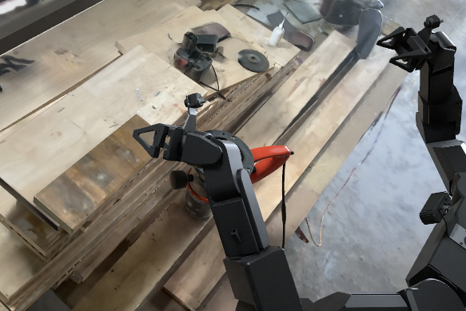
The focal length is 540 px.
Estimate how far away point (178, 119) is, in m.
1.293
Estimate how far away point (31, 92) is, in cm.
162.5
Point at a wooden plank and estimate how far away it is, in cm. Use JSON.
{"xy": [120, 152], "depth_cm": 115.3}
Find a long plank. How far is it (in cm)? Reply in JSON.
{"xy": [168, 237], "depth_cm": 142.0}
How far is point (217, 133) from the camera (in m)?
1.393
